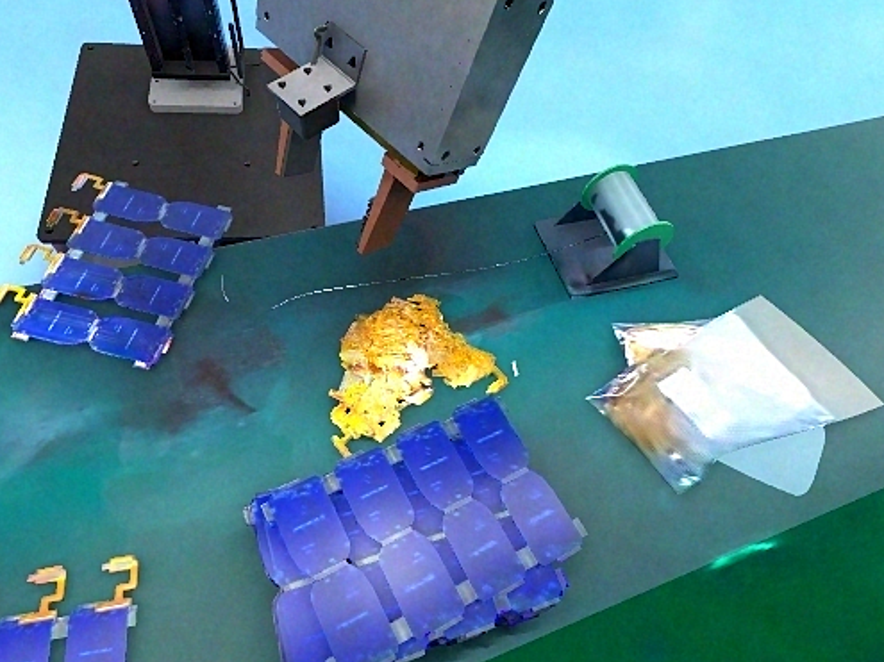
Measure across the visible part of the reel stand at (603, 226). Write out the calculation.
True size ≈ 10.0 cm
Opposite edges: (584, 187), (633, 286)
Size in pixels = √((633 - 584)² + (286 - 187)²) = 110 px
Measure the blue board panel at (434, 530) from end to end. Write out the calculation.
True size ≈ 15.4 cm
Opposite edges: (312, 585), (544, 481)
Size in pixels = √((544 - 312)² + (585 - 481)²) = 254 px
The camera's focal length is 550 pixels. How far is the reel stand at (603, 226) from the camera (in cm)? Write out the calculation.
Depth = focal length · true size / size in pixels = 550 · 10.0 / 110 = 50.0 cm
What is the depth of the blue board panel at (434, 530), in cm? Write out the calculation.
Depth = focal length · true size / size in pixels = 550 · 15.4 / 254 = 33.3 cm
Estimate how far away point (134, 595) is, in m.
0.348
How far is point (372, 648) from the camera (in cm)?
29.9
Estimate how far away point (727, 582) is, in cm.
39.5
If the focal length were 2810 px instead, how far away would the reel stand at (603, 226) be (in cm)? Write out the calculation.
Depth = focal length · true size / size in pixels = 2810 · 10.0 / 110 = 255.5 cm
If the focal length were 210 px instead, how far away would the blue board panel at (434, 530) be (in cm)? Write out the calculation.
Depth = focal length · true size / size in pixels = 210 · 15.4 / 254 = 12.7 cm
